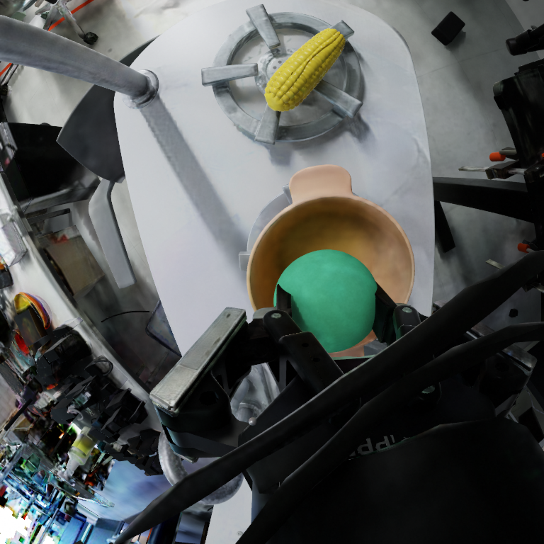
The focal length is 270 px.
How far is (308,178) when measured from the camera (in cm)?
16.0

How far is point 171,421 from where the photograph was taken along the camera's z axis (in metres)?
0.068

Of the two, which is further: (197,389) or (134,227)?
(134,227)

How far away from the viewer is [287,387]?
0.273 feet

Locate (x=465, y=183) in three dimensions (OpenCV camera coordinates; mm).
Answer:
(582, -266, 653)

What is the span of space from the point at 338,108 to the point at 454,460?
23.4 cm

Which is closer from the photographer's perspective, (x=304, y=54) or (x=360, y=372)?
(x=360, y=372)

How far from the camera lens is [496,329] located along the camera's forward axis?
4.067 ft

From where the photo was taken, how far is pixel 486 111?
86.1 cm

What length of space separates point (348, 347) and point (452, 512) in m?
0.132

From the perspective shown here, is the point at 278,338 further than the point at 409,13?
No

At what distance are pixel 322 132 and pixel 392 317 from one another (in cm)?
16.4

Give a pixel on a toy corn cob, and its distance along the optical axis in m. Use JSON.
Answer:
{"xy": [304, 70], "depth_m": 0.157}

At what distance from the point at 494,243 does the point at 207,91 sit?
4.852ft

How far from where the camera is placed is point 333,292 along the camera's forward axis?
13.5 centimetres

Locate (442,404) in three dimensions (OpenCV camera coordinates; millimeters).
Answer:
(52, 41, 66)

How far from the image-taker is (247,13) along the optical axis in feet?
0.525

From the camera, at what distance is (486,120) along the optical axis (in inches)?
34.57
